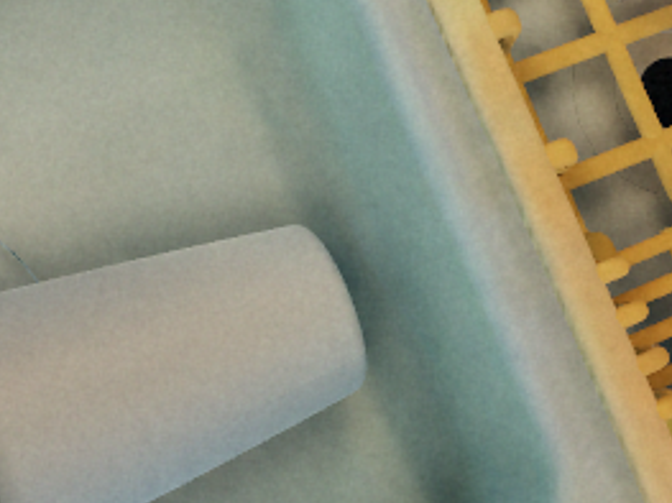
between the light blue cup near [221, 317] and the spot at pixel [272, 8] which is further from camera The spot at pixel [272, 8]
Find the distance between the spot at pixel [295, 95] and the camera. Approx. 267 mm
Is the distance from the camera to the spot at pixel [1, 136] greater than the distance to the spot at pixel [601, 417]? Yes
